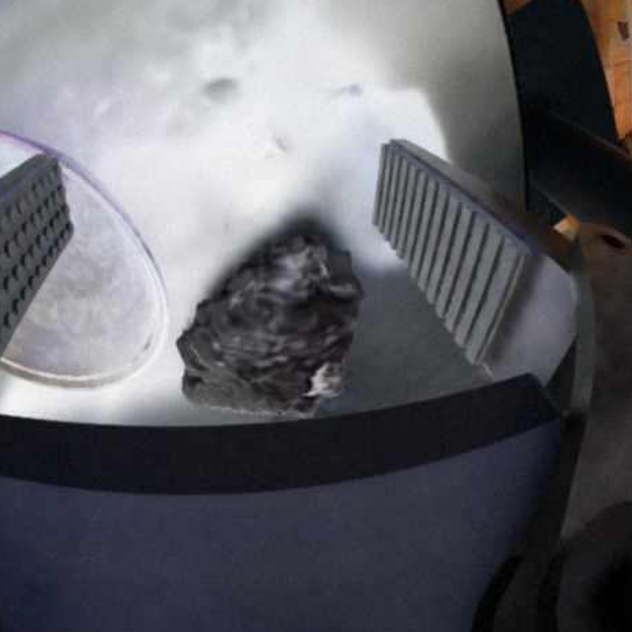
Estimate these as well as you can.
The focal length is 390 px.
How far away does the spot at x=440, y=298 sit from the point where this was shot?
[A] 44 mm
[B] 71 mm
[B] 71 mm
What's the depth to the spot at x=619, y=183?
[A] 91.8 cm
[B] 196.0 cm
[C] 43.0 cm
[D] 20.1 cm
[C] 43.0 cm
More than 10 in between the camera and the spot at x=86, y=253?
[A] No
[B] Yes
[A] No
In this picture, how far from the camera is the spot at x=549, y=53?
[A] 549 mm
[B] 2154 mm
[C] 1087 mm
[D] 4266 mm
[A] 549 mm
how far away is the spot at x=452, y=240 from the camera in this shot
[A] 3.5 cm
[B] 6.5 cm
[B] 6.5 cm
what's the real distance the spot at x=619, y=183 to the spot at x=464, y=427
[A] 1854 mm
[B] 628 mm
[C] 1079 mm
[B] 628 mm
